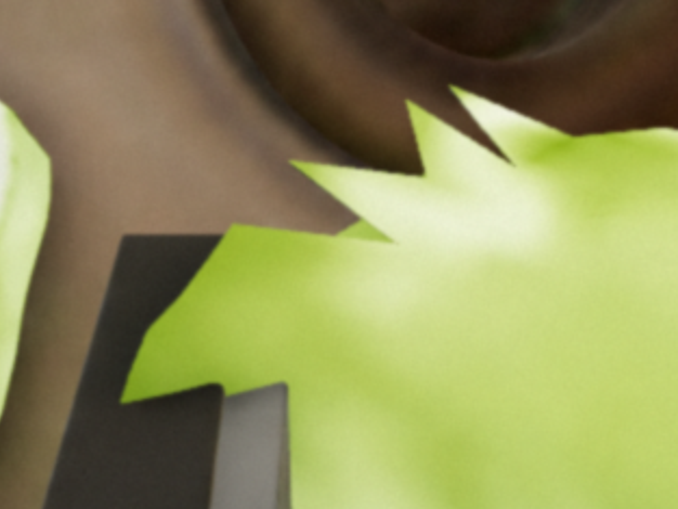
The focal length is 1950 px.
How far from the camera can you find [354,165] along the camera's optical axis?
0.249 m

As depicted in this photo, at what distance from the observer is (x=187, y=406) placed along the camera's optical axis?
0.093m

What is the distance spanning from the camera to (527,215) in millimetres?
102

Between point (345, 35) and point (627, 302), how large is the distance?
154 millimetres

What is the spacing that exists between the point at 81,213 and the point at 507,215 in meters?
0.142

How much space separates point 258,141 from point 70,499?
0.521 feet

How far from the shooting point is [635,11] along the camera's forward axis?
0.851 ft

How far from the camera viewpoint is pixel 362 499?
100 mm

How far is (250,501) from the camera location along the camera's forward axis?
8.9 centimetres

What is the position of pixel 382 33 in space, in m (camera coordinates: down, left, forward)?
(-0.029, -0.006, 0.253)

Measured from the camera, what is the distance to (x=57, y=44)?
24.0 centimetres

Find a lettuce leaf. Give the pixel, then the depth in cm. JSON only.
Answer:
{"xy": [451, 358], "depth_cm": 10.0}

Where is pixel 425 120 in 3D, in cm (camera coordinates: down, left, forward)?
(-0.7, -0.5, 10.3)

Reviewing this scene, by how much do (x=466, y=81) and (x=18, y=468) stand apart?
0.249 feet

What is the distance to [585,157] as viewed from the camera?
10.6 cm
